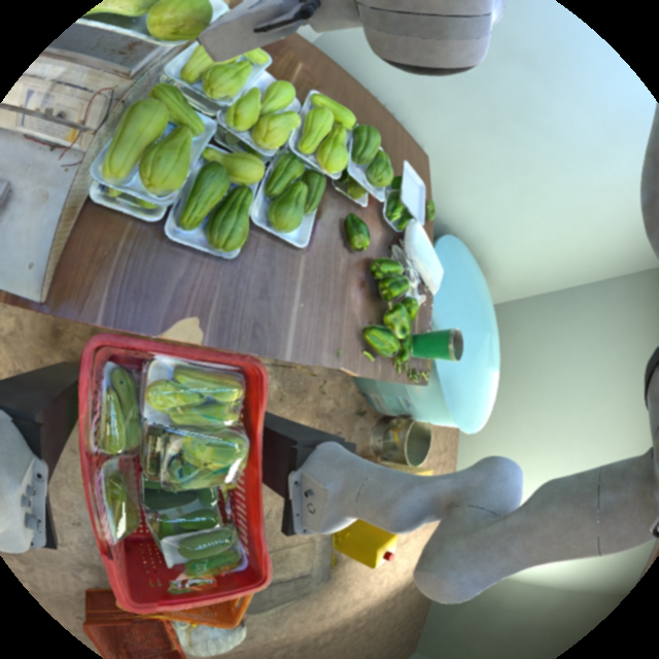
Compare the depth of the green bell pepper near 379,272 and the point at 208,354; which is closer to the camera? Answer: point at 208,354
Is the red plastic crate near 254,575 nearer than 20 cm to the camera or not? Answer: No.
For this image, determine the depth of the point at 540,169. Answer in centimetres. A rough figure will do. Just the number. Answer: 102
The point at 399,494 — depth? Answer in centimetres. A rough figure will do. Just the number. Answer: 36
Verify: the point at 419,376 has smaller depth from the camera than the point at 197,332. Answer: No.
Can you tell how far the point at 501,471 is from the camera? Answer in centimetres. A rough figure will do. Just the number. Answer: 32
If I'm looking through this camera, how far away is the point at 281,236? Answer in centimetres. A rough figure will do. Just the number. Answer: 49
